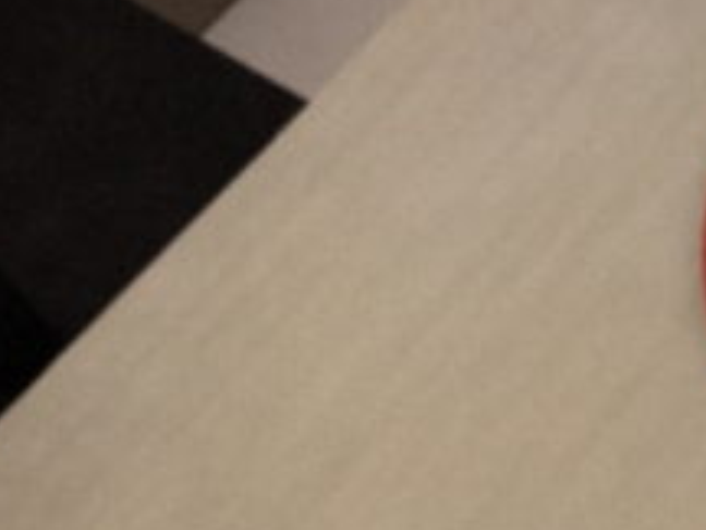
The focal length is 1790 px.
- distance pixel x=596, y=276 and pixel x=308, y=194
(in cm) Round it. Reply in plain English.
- 9 centimeters
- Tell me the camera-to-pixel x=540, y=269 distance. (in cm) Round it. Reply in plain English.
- Approximately 47 centimeters.
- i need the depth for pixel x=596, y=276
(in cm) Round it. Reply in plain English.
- I'd estimate 46 centimeters.
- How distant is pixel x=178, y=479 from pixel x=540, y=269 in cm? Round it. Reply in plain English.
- I'd say 11 centimeters.
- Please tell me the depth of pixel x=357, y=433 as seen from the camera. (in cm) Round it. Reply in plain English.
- Estimated at 46 centimeters.
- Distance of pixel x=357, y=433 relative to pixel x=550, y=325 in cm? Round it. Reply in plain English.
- roughly 6 centimeters
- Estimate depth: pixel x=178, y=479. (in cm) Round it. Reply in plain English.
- The depth is 47 centimeters.
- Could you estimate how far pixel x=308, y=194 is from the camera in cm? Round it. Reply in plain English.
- Somewhere near 51 centimeters.
